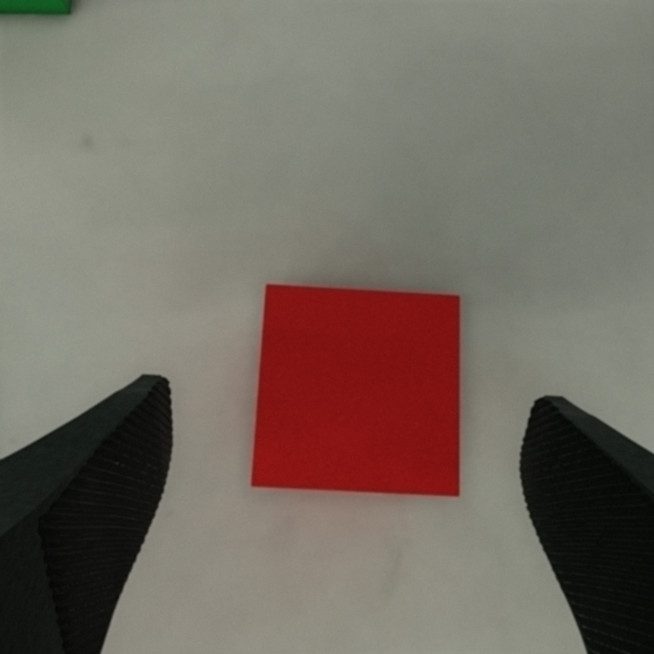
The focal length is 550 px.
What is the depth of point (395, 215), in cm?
19.4
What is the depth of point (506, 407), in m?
0.18
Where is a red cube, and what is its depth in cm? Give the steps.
Position in the image: (382, 394)
Endpoints: (354, 491), (366, 289)
Apparent size = √((366 − 354)² + (491 − 289)²) = 202 px
True size ≈ 4.9 cm
Depth = focal length × true size ÷ apparent size = 550 × 4.9 ÷ 202 = 13.3 cm
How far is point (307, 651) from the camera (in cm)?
16.5
